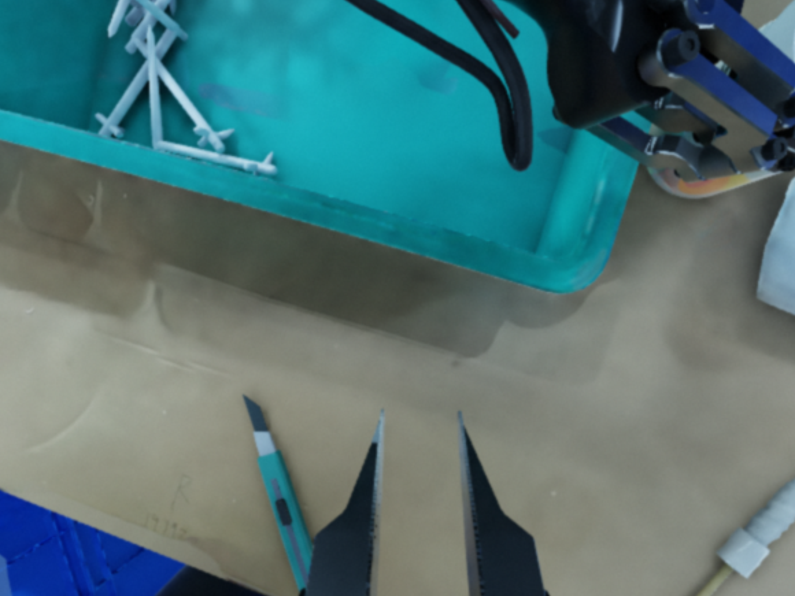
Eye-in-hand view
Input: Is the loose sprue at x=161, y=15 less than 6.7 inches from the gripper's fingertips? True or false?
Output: false
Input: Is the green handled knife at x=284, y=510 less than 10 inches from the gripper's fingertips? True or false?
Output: true
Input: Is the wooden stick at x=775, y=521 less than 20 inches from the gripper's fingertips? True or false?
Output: true
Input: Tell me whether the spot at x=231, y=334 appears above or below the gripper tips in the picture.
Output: above
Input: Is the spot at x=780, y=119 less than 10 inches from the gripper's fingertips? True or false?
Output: true
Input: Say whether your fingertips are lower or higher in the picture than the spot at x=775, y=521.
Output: higher
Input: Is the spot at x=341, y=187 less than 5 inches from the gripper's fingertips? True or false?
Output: false
